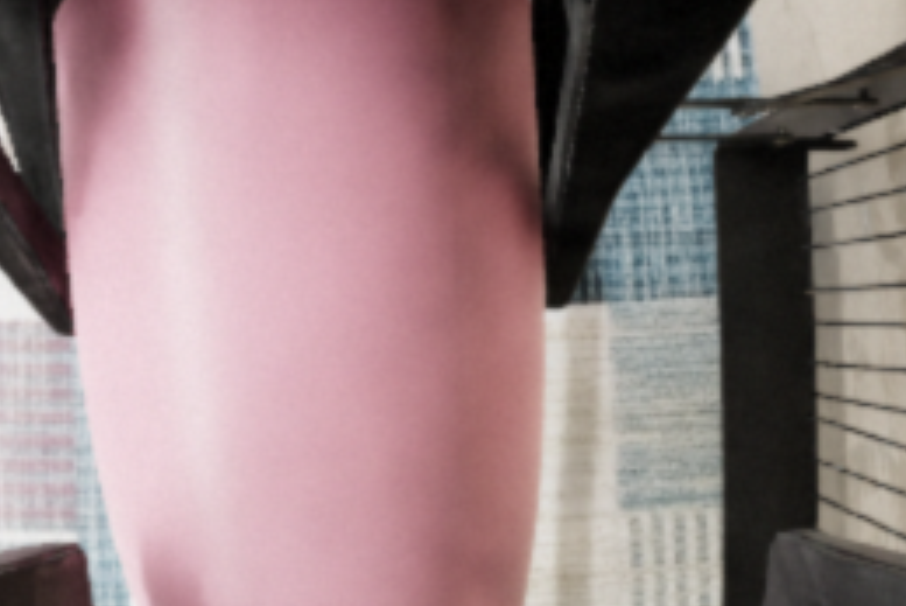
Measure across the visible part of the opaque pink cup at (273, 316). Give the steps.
Physical size ≈ 6.8 cm
Endpoints: (73, 328), (545, 302)
Size in the image = √((545 - 73)² + (328 - 302)²) = 473 px
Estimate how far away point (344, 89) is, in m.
0.146
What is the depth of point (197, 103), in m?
0.145
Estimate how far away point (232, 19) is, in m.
0.146
